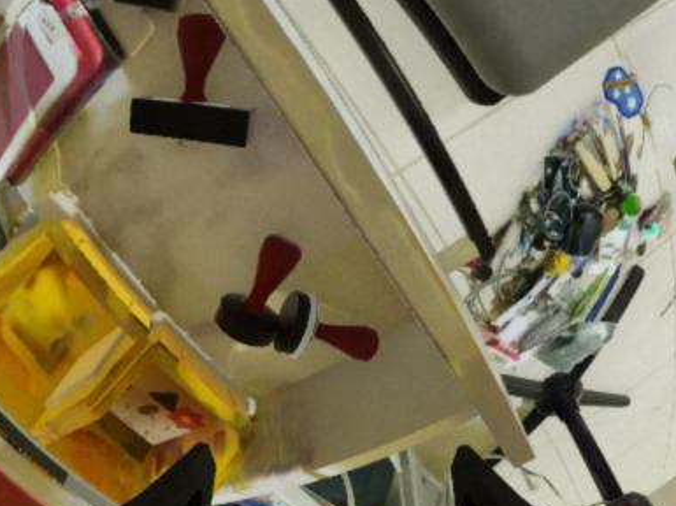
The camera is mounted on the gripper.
Comparing the yellow bin seen at 51,331 and the white power strip seen at 295,503, the smaller distance from the camera belongs to the yellow bin.
Seen from the camera, the round red stamp seen at 295,322 lies at a depth of 22 centimeters.
The distance between the lens and the point at 304,477 is 21 centimeters.
In camera coordinates, the point at 237,162 has a depth of 22 centimeters.
Of the pair the point at 258,101 and the point at 392,350, the one farther out is the point at 392,350.
